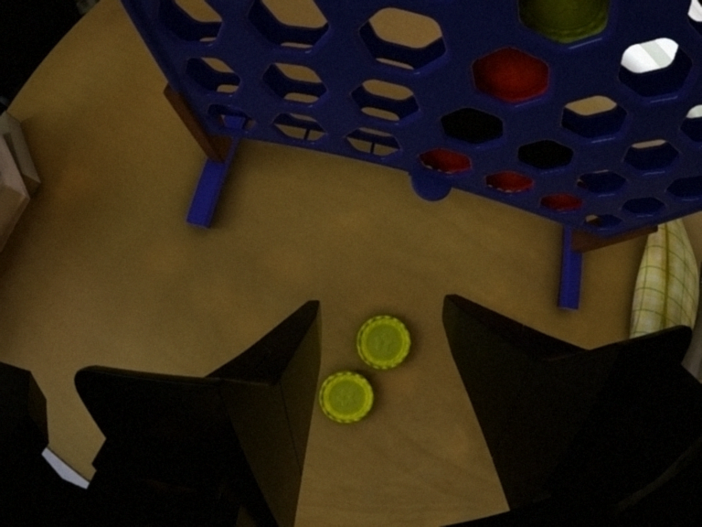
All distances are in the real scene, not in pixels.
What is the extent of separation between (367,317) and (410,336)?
29 millimetres

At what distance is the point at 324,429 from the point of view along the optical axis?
0.593 ft

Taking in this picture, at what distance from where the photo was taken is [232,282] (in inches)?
7.46

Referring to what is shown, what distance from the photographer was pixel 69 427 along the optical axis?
161 mm

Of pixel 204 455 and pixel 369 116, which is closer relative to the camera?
pixel 204 455

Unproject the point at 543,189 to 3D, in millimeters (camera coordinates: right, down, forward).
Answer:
(94, -36, 136)

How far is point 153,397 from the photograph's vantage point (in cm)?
3.6

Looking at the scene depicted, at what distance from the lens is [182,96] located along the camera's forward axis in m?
0.117

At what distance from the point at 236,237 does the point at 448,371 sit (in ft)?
0.520

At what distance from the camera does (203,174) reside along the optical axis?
18.6 cm

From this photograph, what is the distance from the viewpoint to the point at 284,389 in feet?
0.203

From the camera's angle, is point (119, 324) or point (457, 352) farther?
point (119, 324)

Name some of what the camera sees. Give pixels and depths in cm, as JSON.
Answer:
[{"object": "yellow disc", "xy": [345, 389], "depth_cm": 18.1}, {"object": "blue board", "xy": [665, 176], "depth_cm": 8.5}, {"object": "book", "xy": [18, 142], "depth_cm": 17.3}]

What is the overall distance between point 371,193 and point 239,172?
0.088m

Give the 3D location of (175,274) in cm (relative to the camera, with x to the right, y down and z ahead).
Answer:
(-11.2, 0.7, 18.7)

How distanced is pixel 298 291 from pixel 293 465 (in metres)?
0.131

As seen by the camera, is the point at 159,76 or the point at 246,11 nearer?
the point at 246,11

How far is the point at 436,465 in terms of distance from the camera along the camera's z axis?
0.182m
